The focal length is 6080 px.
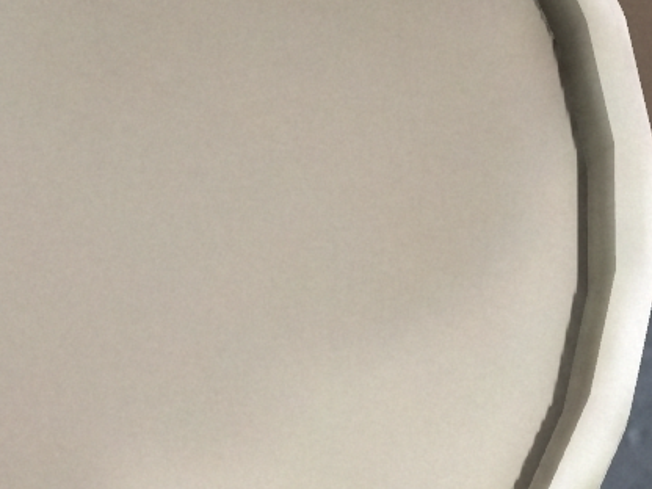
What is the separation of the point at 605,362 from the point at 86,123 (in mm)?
50

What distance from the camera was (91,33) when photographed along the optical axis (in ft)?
1.717

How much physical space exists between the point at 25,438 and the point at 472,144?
4.7cm

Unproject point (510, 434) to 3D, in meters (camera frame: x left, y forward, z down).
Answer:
(-0.015, 0.511, 0.016)

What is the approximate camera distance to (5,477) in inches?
19.95

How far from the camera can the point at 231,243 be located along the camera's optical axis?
516 millimetres

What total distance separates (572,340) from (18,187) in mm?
49

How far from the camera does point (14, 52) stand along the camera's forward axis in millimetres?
522

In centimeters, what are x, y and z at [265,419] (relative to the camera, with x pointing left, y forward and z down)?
(0.5, 51.0, 1.5)

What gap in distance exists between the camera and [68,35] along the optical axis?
1.716 feet

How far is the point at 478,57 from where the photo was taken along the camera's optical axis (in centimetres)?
52.5

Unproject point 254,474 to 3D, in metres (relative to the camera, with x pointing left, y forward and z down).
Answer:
(0.006, 0.508, 0.019)

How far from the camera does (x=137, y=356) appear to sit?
1.679ft

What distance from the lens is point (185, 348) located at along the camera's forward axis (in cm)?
51.2

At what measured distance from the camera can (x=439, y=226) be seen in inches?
20.41
